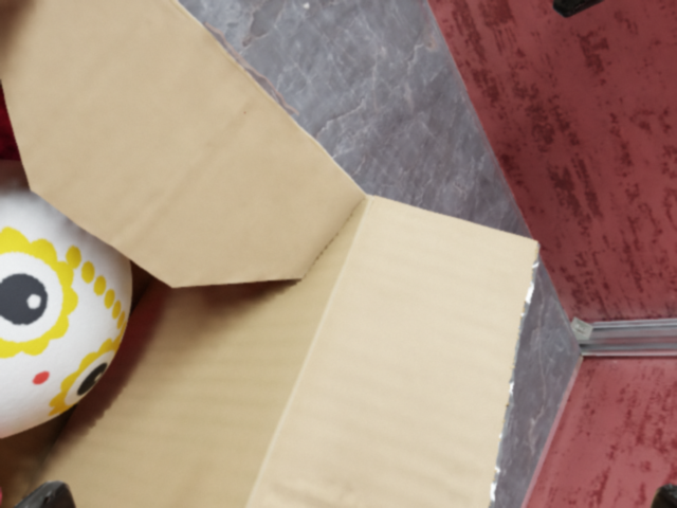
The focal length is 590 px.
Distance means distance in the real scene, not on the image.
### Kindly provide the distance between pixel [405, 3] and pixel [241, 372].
442 mm

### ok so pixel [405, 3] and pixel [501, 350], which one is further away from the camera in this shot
pixel [405, 3]

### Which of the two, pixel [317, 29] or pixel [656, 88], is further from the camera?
pixel [656, 88]

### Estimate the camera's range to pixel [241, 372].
205 mm

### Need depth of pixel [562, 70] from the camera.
595 mm

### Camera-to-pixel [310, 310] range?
199 mm

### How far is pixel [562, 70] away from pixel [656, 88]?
88 mm

